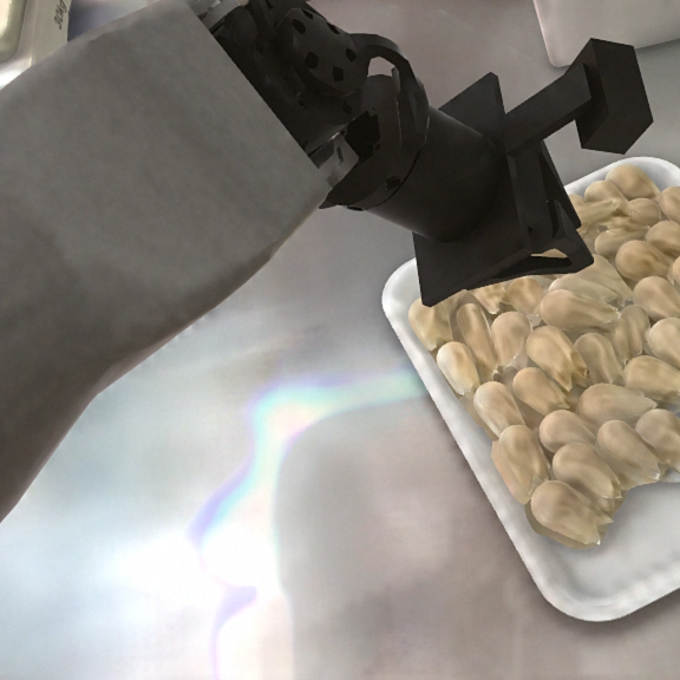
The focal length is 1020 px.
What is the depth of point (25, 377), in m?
0.262
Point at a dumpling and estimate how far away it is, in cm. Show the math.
Position in the image: (632, 461)
Opposite edges: (601, 427), (652, 482)
Span in pixels = √((652 − 601)² + (482 − 427)²) = 75 px
Actual span ≈ 4.6 cm
Distance = focal length × actual span ÷ span in pixels = 1020 × 4.6 ÷ 75 = 62.6 cm
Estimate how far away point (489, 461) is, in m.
0.664
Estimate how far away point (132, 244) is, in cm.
29.7
